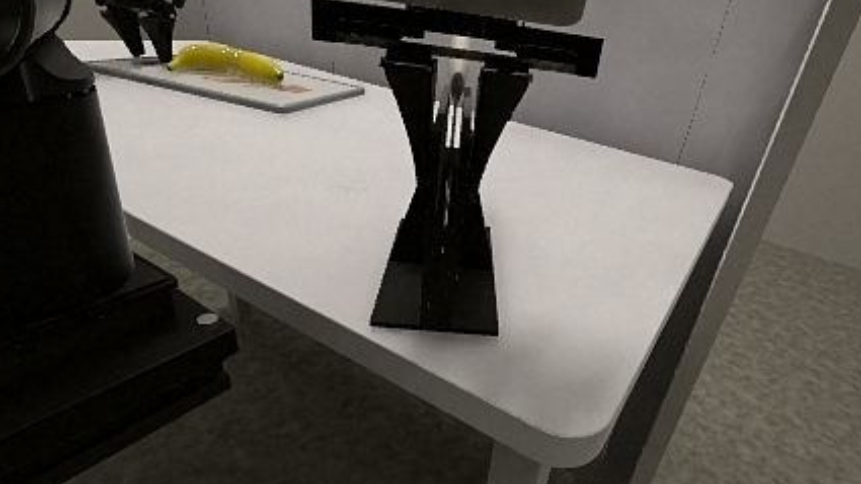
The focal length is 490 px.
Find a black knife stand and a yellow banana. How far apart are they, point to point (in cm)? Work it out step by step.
Black knife stand: pixel (420, 264), depth ≈ 36.5 cm
Yellow banana: pixel (203, 57), depth ≈ 79.8 cm
Offset across the image ≈ 54.7 cm
Depth offset = 79.8 − 36.5 = 43.3 cm
Straight-line distance = √(offset across the image² + depth offset²) = √(54.7² + 43.3²) = 69.8 cm
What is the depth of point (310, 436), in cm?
112.5
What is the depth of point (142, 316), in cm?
22.4
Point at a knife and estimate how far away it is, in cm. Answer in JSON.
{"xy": [456, 71], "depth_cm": 32.8}
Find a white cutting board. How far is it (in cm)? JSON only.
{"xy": [252, 90], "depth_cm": 74.5}
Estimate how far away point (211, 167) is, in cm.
48.9
